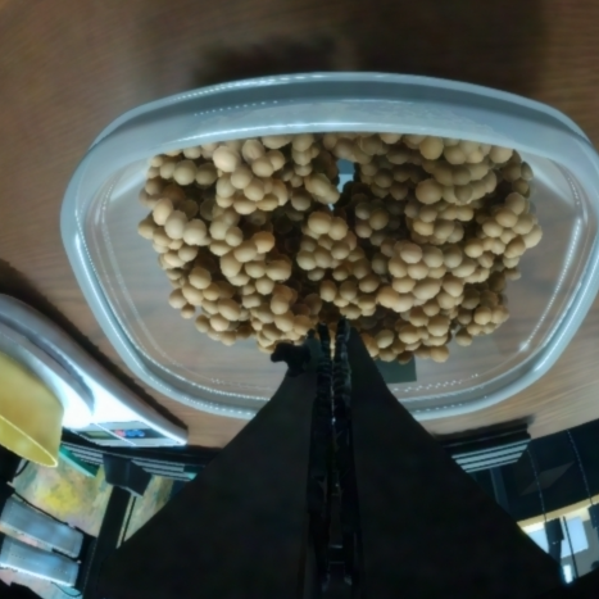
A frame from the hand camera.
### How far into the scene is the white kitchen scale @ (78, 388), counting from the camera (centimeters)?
Approximately 24.2 centimeters.

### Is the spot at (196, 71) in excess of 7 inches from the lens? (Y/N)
N.

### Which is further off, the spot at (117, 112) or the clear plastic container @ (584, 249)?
The spot at (117, 112).

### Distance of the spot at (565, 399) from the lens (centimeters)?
Approximately 27.7 centimeters.

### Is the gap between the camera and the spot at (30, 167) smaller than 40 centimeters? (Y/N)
Y.

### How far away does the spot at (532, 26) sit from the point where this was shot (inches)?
Approximately 3.6 inches.

